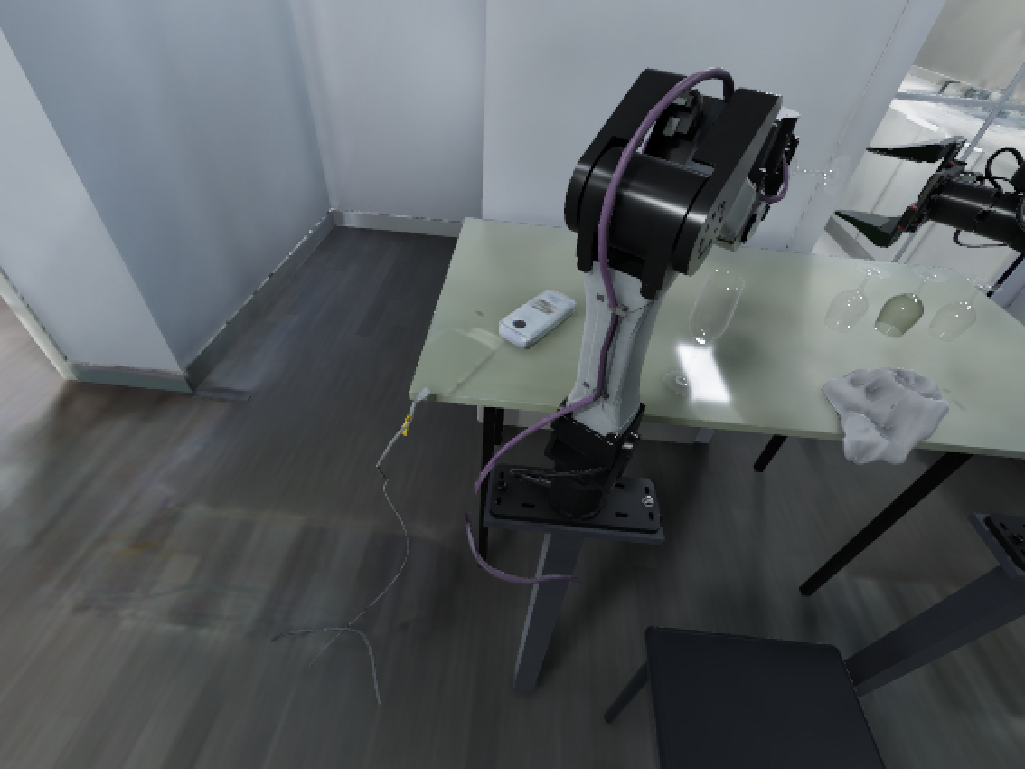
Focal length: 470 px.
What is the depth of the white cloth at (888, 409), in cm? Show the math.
Physical span: about 13.1 cm
Endpoints: (875, 369), (905, 457)
Apparent span = sqrt((905 - 875)^2 + (457 - 369)^2) = 93 px
Depth = focal length * physical span / apparent span = 470 * 13.1 / 93 = 66.2 cm
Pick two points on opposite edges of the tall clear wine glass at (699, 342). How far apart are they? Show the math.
Physical span: about 20.0 cm
Endpoints: (679, 394), (728, 271)
Apparent span = sqrt((728 - 679)^2 + (394 - 271)^2) = 132 px
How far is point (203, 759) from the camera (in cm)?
92.1
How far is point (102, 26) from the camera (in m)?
1.166
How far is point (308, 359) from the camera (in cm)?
178.8
